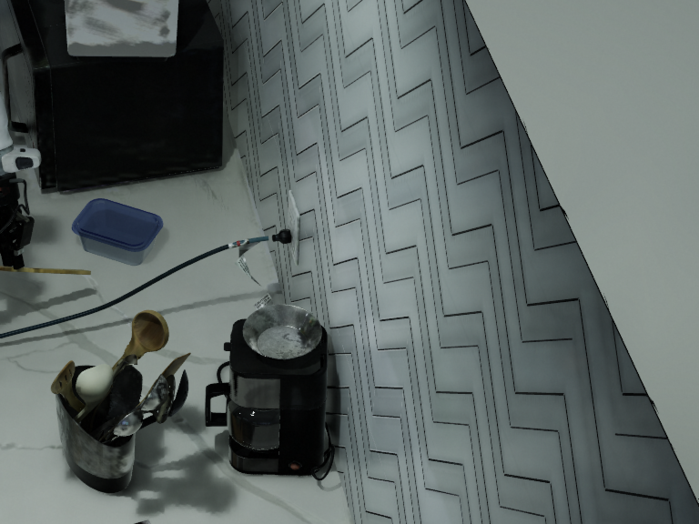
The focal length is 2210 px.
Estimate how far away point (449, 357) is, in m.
3.03
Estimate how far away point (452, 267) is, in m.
2.95
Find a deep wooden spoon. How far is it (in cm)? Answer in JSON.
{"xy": [149, 327], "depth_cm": 381.0}
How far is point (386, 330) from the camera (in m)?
3.41
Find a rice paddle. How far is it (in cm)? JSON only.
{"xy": [96, 389], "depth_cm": 381.7}
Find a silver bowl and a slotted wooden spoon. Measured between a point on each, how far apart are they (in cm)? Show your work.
Silver bowl: pixel (270, 326), depth ≈ 385.3 cm
Slotted wooden spoon: pixel (65, 392), depth ≈ 379.7 cm
Gap across the image ≈ 36.8 cm
Depth gap = 385.3 - 379.7 = 5.6 cm
Total distance = sqrt(gap across the image^2 + depth gap^2) = sqrt(36.8^2 + 5.6^2) = 37.2 cm
